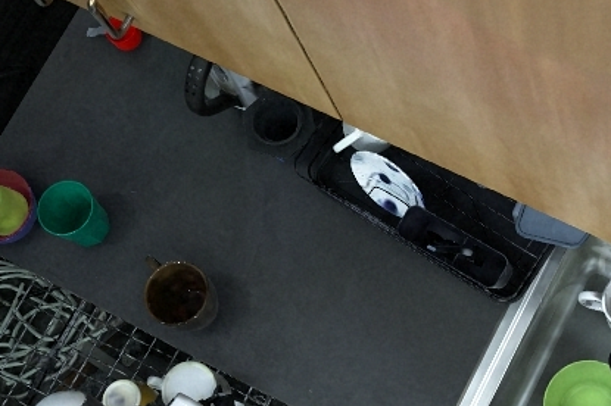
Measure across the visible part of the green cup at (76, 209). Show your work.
True size ≈ 8.5 cm
Edges: (65, 238), (85, 186)
Size in the image = √((85 − 65)² + (238 − 186)²) = 56 px
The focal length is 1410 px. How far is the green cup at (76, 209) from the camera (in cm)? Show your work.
Depth = focal length × true size / size in the image = 1410 × 8.5 / 56 = 214.0 cm
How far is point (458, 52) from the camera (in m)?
1.25
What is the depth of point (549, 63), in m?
1.17
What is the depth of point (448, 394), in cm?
210.4
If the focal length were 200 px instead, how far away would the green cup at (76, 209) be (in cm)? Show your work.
Depth = focal length × true size / size in the image = 200 × 8.5 / 56 = 30.4 cm
